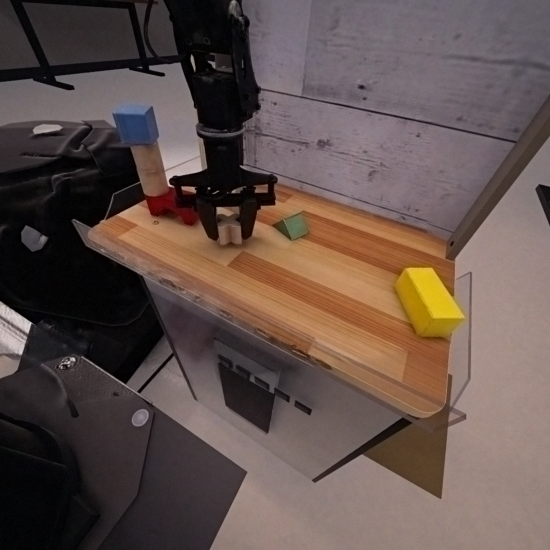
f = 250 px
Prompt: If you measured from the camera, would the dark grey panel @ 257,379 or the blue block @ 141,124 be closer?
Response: blue block

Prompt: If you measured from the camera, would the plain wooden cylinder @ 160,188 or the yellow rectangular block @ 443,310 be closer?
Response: yellow rectangular block

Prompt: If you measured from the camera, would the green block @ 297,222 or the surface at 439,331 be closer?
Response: surface at 439,331

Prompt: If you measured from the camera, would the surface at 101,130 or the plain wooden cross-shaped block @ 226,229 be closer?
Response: plain wooden cross-shaped block @ 226,229

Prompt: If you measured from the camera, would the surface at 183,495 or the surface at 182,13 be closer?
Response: surface at 183,495

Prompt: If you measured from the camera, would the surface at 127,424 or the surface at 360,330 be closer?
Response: surface at 127,424

